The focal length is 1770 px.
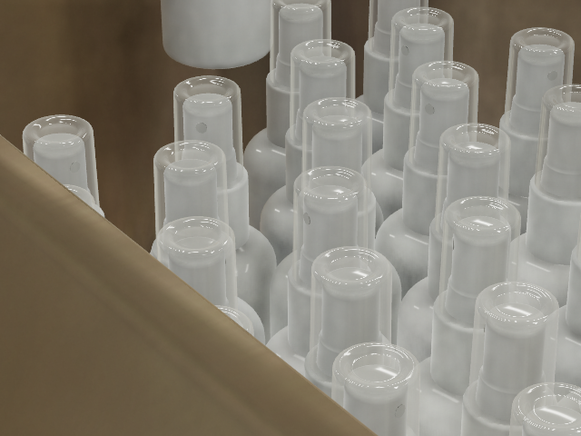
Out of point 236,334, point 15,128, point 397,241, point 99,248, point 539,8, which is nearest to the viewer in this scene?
point 236,334

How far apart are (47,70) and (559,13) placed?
0.630 feet

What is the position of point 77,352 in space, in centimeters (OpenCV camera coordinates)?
(-3.9, 2.5, 32.3)

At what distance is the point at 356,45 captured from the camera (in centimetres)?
66.6

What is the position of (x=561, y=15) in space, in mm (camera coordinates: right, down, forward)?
(87, -65, 568)

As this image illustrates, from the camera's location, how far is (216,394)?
0.299 m

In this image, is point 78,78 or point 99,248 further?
point 78,78

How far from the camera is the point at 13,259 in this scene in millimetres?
344

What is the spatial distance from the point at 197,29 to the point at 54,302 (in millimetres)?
284

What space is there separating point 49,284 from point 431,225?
0.598 ft

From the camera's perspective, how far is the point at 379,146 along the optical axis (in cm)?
59.9

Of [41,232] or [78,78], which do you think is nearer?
[41,232]

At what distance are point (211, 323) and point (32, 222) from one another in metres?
0.051

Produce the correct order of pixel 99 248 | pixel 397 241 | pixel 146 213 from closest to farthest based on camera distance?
pixel 99 248 < pixel 397 241 < pixel 146 213

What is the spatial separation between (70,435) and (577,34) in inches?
11.73

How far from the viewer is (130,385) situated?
0.312 metres

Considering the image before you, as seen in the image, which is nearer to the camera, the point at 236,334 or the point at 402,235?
the point at 236,334

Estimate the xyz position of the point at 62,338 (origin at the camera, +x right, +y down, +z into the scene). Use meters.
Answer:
(-0.042, 0.022, 0.327)

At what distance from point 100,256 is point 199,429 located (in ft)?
0.166

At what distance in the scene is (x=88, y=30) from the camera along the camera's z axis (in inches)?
25.57

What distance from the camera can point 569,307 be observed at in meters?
0.486

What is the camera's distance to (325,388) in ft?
1.412

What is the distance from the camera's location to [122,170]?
686 mm
